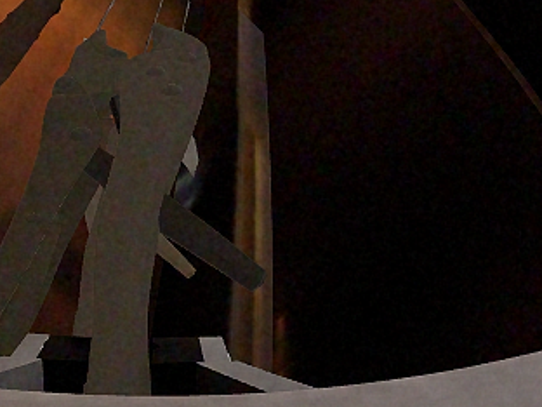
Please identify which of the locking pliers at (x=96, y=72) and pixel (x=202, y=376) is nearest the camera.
pixel (x=202, y=376)
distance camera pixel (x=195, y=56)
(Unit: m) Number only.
0.200
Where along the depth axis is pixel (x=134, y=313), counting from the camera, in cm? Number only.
10.1
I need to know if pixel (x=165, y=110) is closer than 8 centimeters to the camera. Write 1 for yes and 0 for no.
0
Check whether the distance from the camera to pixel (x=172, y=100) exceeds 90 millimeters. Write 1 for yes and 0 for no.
1
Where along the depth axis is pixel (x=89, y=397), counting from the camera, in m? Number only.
0.057
